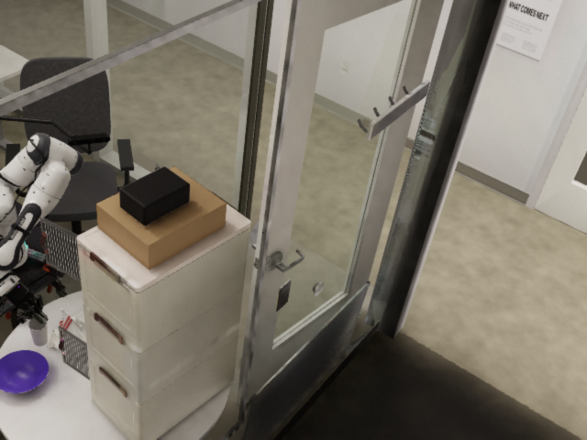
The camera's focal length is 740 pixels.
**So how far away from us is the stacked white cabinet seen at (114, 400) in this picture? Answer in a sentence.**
The stacked white cabinet seen at (114, 400) is at a depth of 2.60 m.

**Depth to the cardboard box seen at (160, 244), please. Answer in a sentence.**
The camera's distance to the cardboard box seen at (160, 244) comes out to 2.14 m.

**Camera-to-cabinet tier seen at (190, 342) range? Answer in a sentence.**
From the lens, the cabinet tier seen at (190, 342) is about 2.48 m away.

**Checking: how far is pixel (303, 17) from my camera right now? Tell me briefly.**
The camera depth at pixel (303, 17) is 2.36 m.

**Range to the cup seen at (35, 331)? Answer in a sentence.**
Looking through the camera, the cup seen at (35, 331) is about 2.69 m away.

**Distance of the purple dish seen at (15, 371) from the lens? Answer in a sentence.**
The distance from the camera to the purple dish seen at (15, 371) is 2.81 m.

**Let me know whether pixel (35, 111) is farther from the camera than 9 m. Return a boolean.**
false

